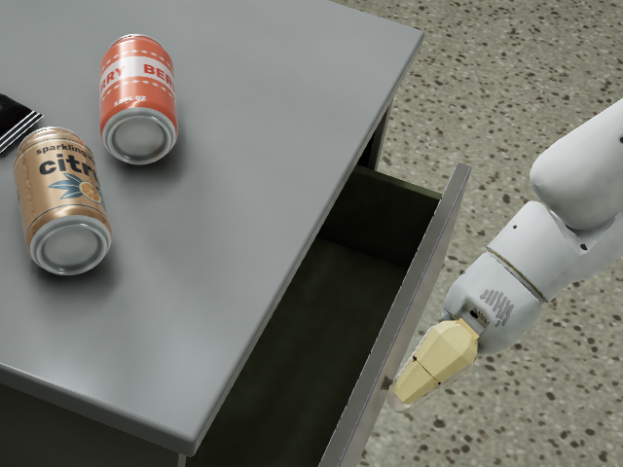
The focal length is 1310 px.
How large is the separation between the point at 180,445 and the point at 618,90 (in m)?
2.135

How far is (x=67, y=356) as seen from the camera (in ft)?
3.117

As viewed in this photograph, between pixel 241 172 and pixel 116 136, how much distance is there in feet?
0.372

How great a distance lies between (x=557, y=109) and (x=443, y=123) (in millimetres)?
270

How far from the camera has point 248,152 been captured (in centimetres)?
115.0

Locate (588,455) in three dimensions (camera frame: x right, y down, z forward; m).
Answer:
(0.443, 0.356, 2.088)

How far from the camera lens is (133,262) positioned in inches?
40.56

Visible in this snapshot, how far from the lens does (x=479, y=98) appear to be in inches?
108.71

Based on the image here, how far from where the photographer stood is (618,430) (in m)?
2.136

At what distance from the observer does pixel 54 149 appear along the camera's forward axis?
1.018m

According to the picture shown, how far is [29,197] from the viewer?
0.993m

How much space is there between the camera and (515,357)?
2223 millimetres

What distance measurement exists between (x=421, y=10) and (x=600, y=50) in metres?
0.416

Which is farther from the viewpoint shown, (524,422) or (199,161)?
(524,422)

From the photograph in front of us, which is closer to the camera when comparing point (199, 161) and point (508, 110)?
point (199, 161)

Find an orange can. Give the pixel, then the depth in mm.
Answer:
(63, 174), 998 mm

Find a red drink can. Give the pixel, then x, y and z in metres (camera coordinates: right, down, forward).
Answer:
(138, 118), at (-0.142, -0.095, 1.072)

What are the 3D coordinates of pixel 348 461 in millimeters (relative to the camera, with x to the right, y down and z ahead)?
(32, 203, 1162)

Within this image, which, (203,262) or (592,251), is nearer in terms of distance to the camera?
(203,262)
